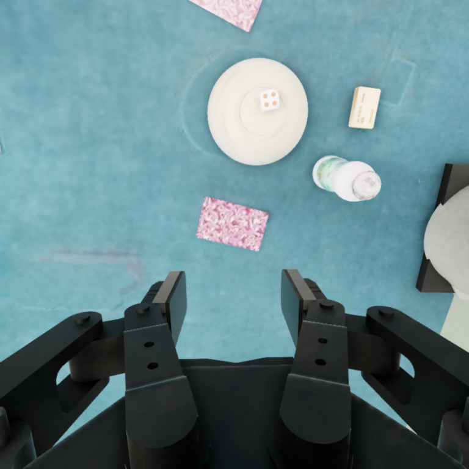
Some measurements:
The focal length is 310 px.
> How far must the fingertips go to be at the cream eraser block in mm?
301 mm
> from the fingertips, is the cream bowl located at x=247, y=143 under 100 mm away
Write 1 for yes and 0 for no.
0
> According to the camera on the gripper, do we move up or down to point at the white bottle located at x=333, y=168?
up
> what correction lines the end effector up with the white die? horizontal and vertical
(in mm)
right: 33 mm, up: 113 mm
> How far is it, along the gripper's heading, from the fingertips to the white die in mm?
171 mm
> Check whether the white bottle located at x=333, y=168 lies right of the TCP. Write 1 for yes and 0 for no.
1
